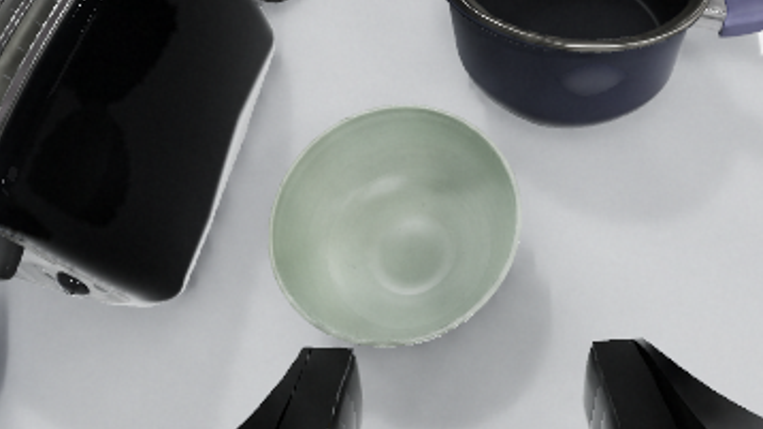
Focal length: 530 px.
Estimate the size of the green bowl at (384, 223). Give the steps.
Physical size ~ 13.2 cm
Edge pixels: (269, 226), (521, 226)
Size in the image = 521 - 269 = 252 px
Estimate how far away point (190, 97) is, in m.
0.282
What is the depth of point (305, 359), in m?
0.115
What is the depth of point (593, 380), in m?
0.107
